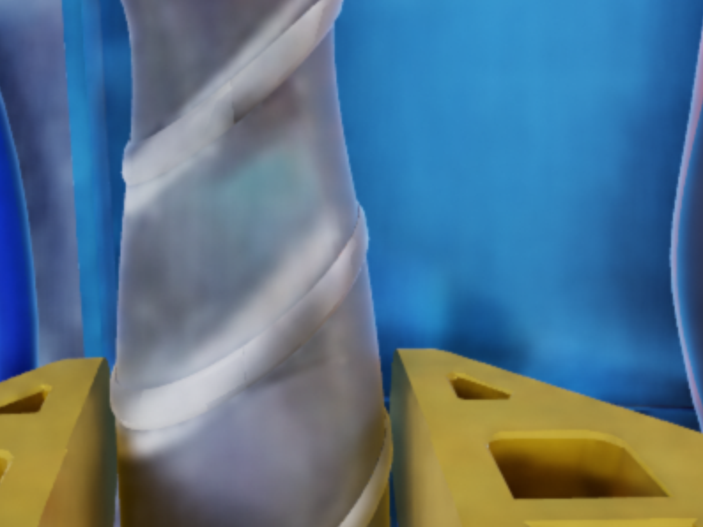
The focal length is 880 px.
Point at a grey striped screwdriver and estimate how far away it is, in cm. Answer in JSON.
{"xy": [236, 227], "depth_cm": 7.1}
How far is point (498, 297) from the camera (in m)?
0.106
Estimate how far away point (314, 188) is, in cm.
7.3
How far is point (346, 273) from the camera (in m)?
0.074
